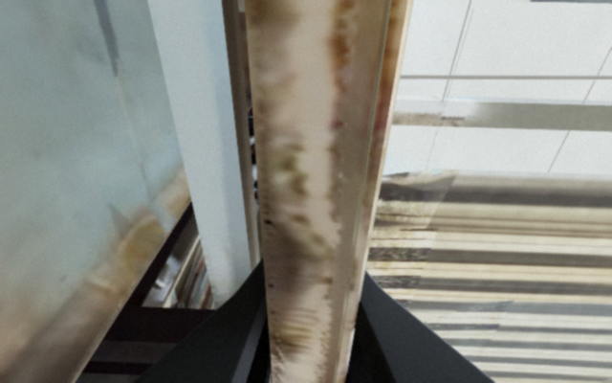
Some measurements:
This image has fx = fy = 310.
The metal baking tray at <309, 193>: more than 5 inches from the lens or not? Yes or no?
no
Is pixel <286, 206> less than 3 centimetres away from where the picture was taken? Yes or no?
no
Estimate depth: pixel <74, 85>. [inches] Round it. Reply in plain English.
Pixel <74, 85> sits 6 inches from the camera.
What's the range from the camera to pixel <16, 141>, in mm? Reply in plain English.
The camera sees pixel <16, 141> at a depth of 120 millimetres.
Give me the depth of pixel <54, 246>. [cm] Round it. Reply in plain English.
The distance between the lens and pixel <54, 246> is 14 centimetres.
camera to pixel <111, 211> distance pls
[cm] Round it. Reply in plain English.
In this image, the depth of pixel <111, 211> is roughly 18 centimetres.
